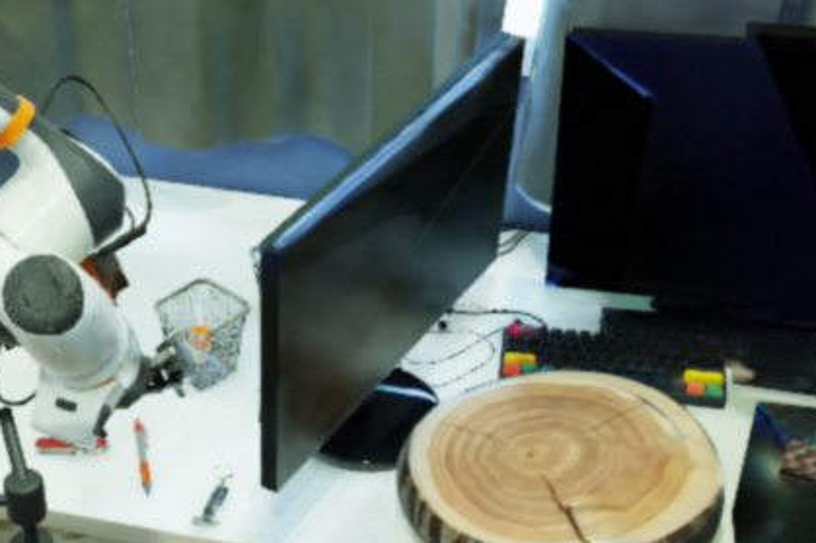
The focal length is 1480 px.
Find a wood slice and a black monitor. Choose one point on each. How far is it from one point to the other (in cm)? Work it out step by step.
Wood slice: pixel (643, 516), depth ≈ 167.4 cm
Black monitor: pixel (357, 308), depth ≈ 165.7 cm
Gap in the image plane ≈ 40.1 cm
Depth gap = 167.4 - 165.7 = 1.7 cm
Total distance = √(gap in the image plane² + depth gap²) = √(40.1² + 1.7²) = 40.1 cm
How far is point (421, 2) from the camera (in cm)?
190.9
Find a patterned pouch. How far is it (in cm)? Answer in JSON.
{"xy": [799, 470], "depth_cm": 182.3}
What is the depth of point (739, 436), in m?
1.896
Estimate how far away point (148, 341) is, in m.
2.038
